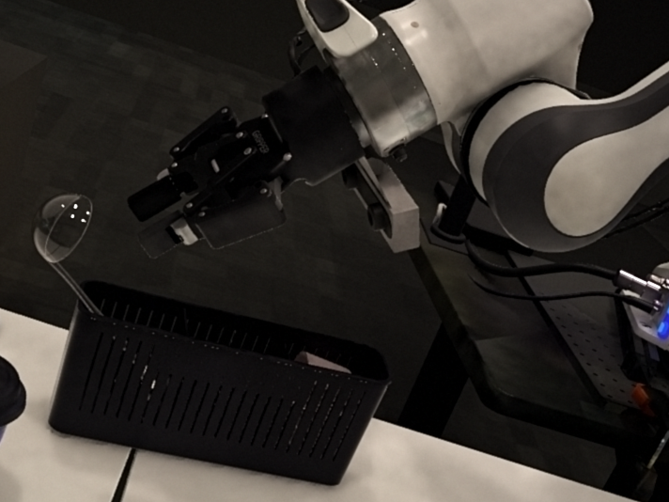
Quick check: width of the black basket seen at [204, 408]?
The black basket seen at [204, 408] measures 12.5 centimetres across.
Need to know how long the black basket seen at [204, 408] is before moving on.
A ruler laid along the black basket seen at [204, 408] would read about 25.3 centimetres.
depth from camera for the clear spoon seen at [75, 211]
The range from the camera to the clear spoon seen at [75, 211] is 71.8 centimetres.
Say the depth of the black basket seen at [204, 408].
The black basket seen at [204, 408] has a depth from the camera of 82.2 centimetres.
